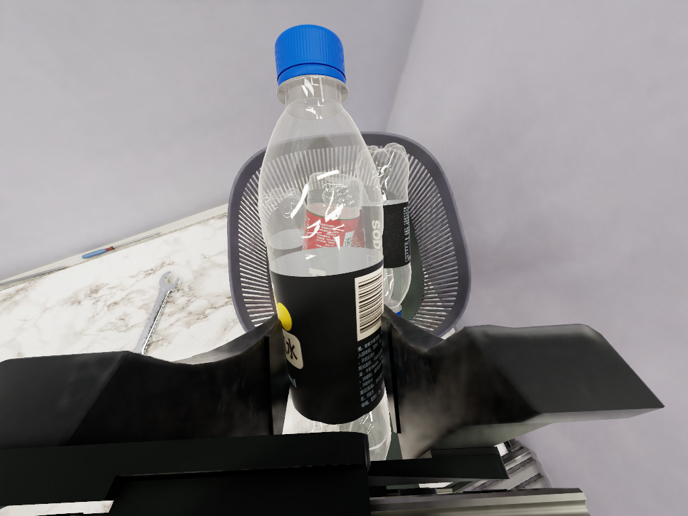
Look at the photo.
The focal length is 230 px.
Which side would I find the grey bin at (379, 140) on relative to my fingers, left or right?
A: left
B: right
B: right
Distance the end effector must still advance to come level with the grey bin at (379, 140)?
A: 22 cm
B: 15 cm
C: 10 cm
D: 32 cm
A: 22 cm
